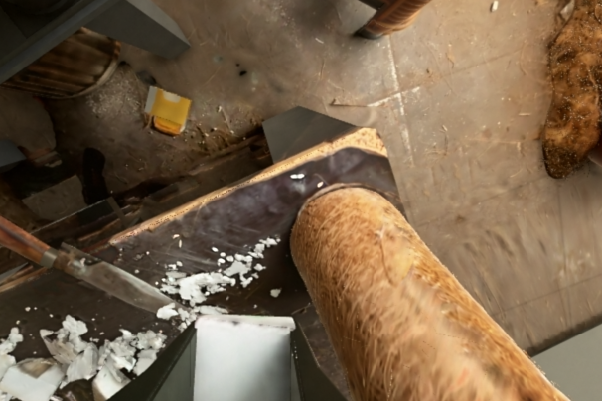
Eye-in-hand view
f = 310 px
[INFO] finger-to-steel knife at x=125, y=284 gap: 10.8 inches
